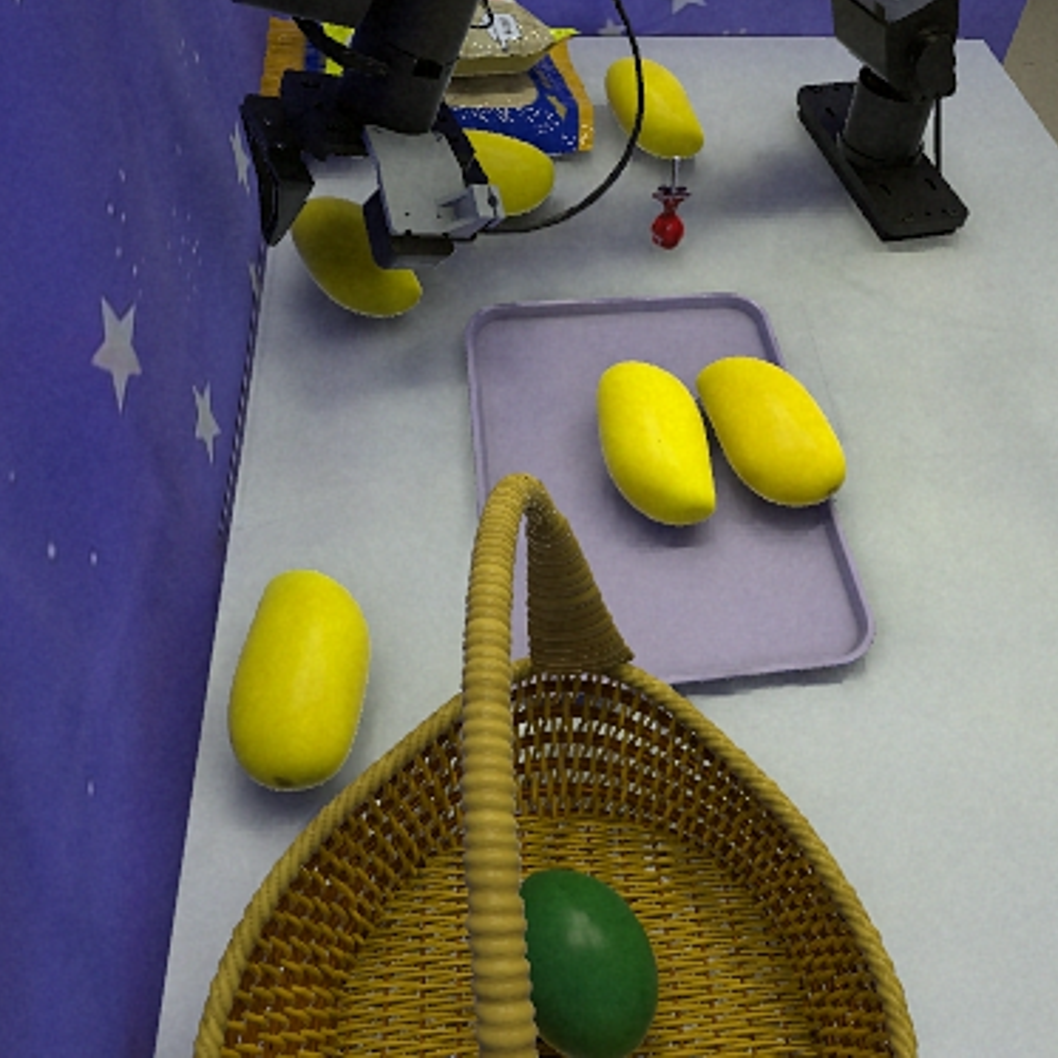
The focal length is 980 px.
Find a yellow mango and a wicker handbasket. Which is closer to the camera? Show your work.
Yellow mango: pixel (310, 636), depth ≈ 45.8 cm
Wicker handbasket: pixel (560, 571), depth ≈ 37.1 cm
Comparison: 37.1 < 45.8
Closer to the camera: wicker handbasket
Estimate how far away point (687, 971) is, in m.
0.419
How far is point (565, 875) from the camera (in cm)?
39.3
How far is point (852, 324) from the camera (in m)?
0.703
